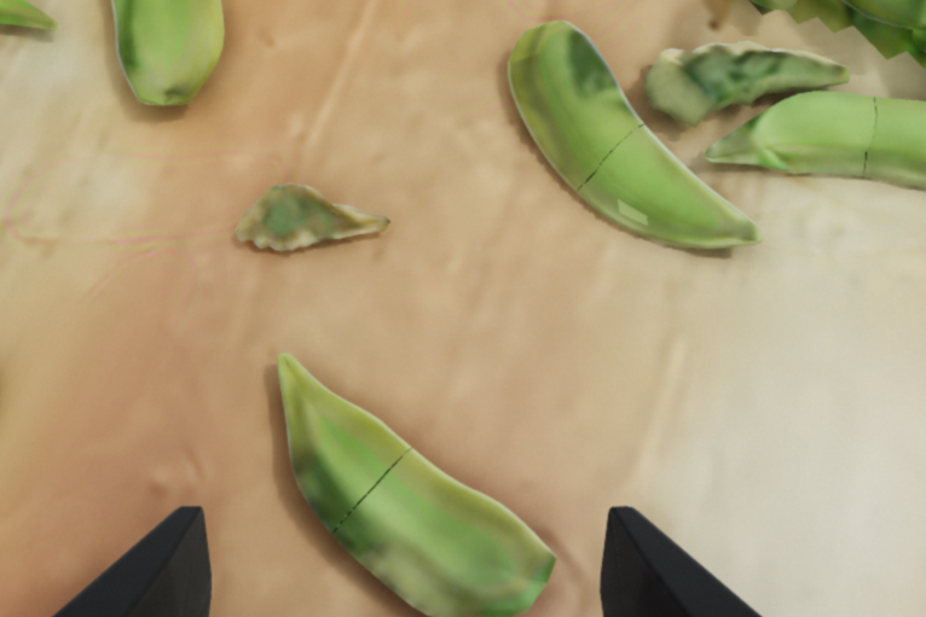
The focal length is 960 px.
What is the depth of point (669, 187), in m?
0.166
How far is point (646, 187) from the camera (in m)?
0.168
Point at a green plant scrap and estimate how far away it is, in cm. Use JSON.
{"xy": [672, 77], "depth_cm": 17.7}
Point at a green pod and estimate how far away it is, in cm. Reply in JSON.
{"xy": [400, 534], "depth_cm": 14.2}
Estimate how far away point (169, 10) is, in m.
0.178
